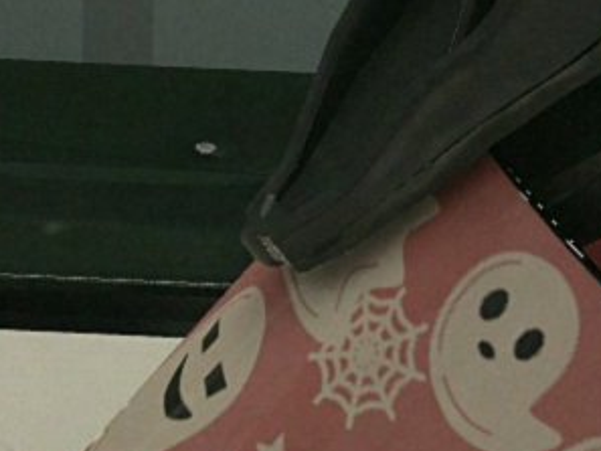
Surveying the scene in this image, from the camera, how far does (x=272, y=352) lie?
329 millimetres

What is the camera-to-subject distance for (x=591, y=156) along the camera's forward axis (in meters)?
0.31

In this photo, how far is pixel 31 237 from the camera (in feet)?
2.55

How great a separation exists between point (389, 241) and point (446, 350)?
0.02 metres

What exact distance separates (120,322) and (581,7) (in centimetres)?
48.0

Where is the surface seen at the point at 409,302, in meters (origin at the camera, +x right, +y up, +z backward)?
(0.012, -0.008, -0.317)

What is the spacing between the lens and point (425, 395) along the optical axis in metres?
0.31

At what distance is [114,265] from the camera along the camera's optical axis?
2.505 feet

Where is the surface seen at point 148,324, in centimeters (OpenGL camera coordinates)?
(-4.0, -2.6, -77.1)

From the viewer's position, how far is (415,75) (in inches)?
12.84

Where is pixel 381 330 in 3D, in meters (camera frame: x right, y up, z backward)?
(0.009, -0.011, -0.318)

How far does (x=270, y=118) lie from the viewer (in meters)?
0.84

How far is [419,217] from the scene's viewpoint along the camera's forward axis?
1.051ft

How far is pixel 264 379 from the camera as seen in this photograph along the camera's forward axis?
0.33 meters
